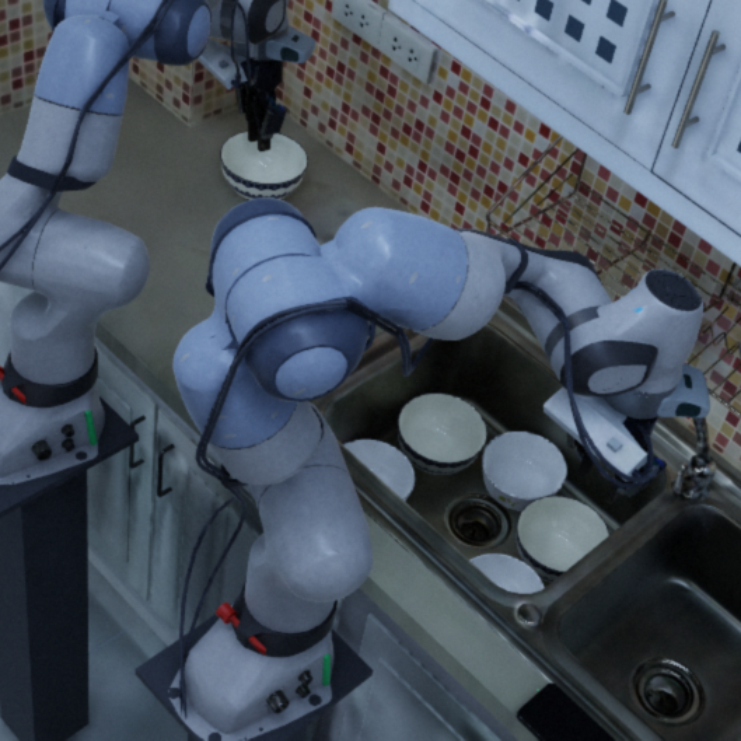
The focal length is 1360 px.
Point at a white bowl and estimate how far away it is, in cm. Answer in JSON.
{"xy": [518, 468], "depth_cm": 232.6}
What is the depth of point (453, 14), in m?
1.732
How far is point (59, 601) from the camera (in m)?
2.157
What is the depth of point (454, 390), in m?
2.398
